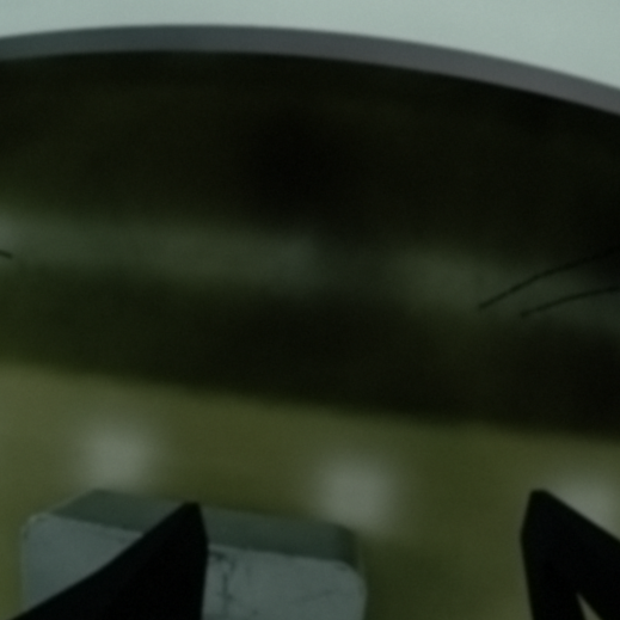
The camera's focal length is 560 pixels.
- How long would a straight line from point (32, 527) to point (200, 210) be?
A) 36.1 cm B) 22.2 cm C) 13.7 cm D) 58.7 cm
- D)
- Quick one: depth of point (32, 527)?
A) 69.3 cm B) 121.1 cm
- A)
- Point (589, 436) is how far from the camera?
A) 89.9 cm B) 165.7 cm
- A)
